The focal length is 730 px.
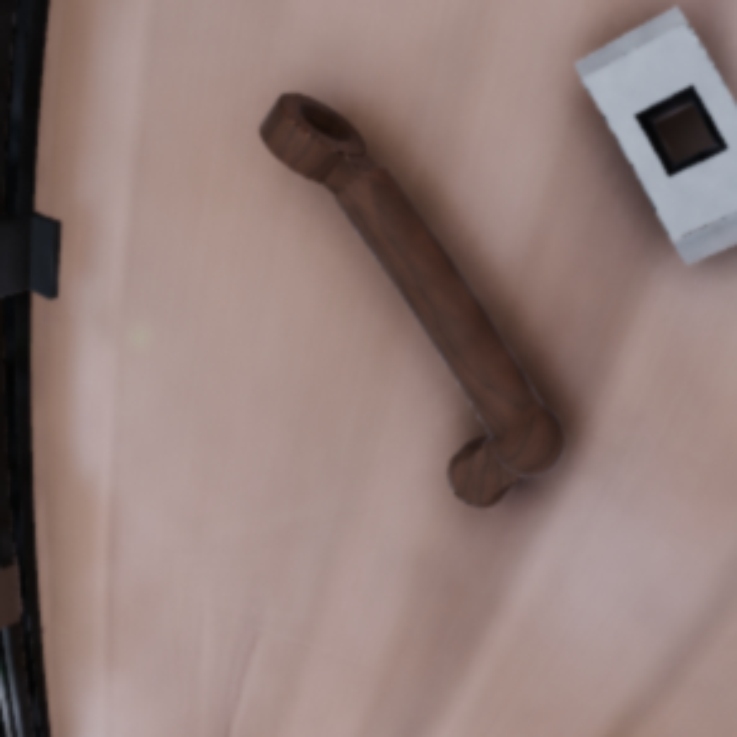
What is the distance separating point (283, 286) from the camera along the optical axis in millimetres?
184

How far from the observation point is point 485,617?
0.178m

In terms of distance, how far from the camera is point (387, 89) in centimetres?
15.6

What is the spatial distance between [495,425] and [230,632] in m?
0.138

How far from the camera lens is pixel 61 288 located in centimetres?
23.0

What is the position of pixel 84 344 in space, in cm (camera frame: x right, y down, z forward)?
(-9.4, -1.1, 23.2)

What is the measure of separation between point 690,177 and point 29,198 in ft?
0.649

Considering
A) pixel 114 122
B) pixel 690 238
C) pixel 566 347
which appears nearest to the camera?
pixel 690 238

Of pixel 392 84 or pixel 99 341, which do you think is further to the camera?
pixel 99 341

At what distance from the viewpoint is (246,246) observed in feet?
0.614

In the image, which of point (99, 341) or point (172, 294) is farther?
point (99, 341)

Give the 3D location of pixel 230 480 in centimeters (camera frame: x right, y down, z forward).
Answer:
(-4.1, 3.3, 21.3)

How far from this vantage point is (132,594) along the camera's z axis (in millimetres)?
260

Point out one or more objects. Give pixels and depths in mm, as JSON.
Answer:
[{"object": "brown rafter", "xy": [437, 309], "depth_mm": 146}, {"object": "capital", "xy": [642, 69], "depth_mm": 114}]

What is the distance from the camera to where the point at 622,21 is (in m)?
0.127

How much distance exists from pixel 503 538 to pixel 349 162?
93 mm

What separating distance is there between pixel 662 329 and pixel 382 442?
0.075 meters

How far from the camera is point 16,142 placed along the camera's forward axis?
0.213 m
